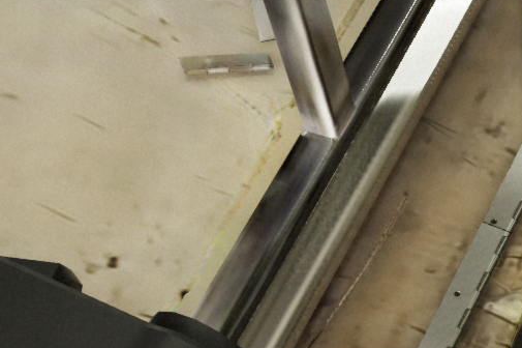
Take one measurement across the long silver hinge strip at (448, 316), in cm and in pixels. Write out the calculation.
True span ≈ 1.8 cm
Edges: (436, 310), (466, 325)
Span in the image = √((466 − 436)² + (325 − 310)²) = 34 px
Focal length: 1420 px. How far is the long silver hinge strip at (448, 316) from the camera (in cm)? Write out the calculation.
Depth = focal length × true span / span in the image = 1420 × 1.8 / 34 = 75.2 cm
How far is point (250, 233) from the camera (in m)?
0.776
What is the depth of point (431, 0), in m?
0.864
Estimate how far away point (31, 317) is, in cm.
35.3
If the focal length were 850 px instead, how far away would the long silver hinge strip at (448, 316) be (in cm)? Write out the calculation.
Depth = focal length × true span / span in the image = 850 × 1.8 / 34 = 45.0 cm
